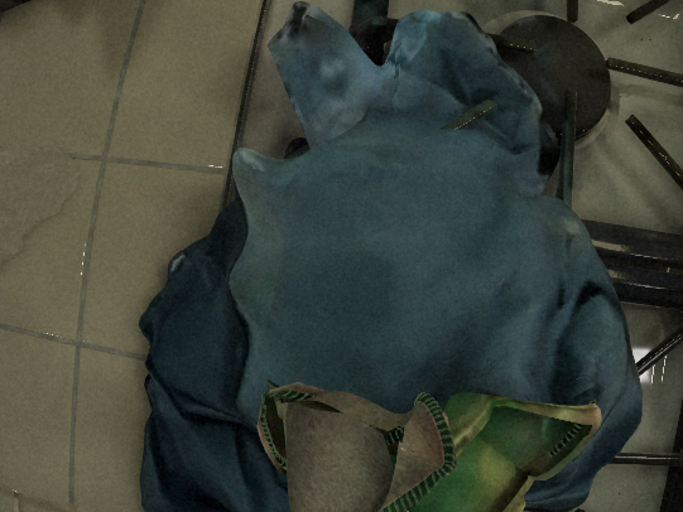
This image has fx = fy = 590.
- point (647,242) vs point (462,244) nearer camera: point (462,244)
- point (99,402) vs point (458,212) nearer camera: point (458,212)
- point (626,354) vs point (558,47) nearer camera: point (626,354)
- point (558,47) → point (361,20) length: 12.4 cm
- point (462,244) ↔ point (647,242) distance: 15.1 cm
